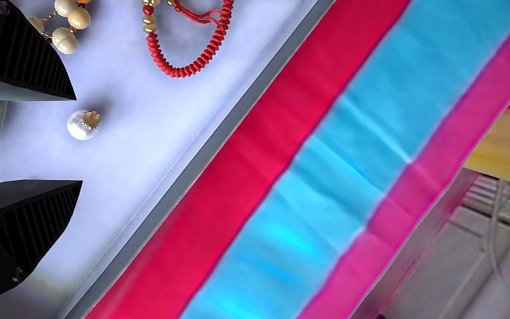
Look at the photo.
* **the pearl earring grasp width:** 1.5 cm
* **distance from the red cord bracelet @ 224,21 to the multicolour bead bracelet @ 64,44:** 7.3 cm
